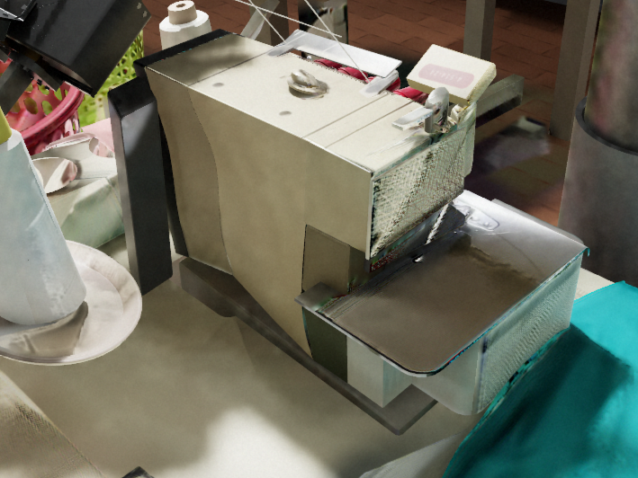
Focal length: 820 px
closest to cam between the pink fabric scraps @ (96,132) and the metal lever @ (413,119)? the metal lever
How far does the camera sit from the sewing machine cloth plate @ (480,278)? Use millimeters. about 603 mm
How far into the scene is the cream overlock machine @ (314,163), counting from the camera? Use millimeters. about 558 mm
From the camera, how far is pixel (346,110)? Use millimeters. about 589 mm
